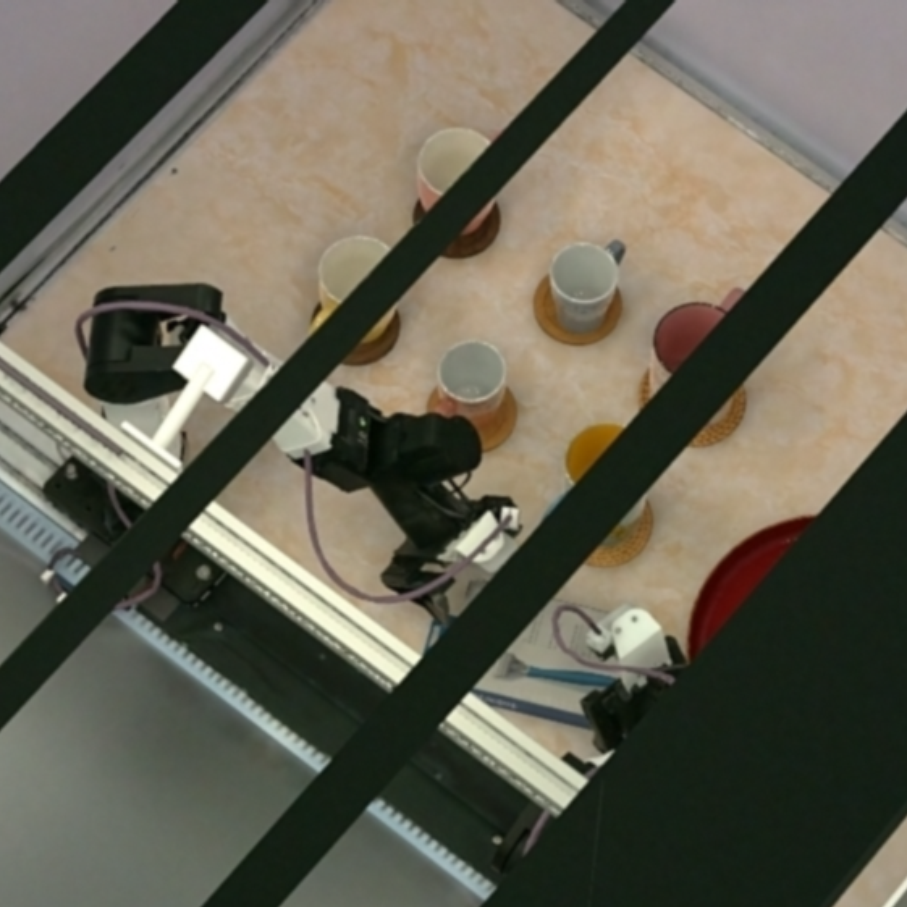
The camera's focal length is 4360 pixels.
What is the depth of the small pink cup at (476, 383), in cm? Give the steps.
True size: about 7.0 cm
Endpoints: (438, 367), (502, 395)
Size in the image = sqrt((502 - 438)^2 + (395 - 367)^2) = 70 px
Depth = focal length * true size / size in the image = 4360 * 7.0 / 70 = 436.0 cm
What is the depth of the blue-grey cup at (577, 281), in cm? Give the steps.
True size: about 7.0 cm
Endpoints: (549, 274), (614, 291)
Size in the image = sqrt((614 - 549)^2 + (291 - 274)^2) = 67 px
Depth = focal length * true size / size in the image = 4360 * 7.0 / 67 = 455.5 cm
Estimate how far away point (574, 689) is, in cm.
424.2
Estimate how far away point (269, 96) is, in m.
4.573
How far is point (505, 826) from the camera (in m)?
4.214
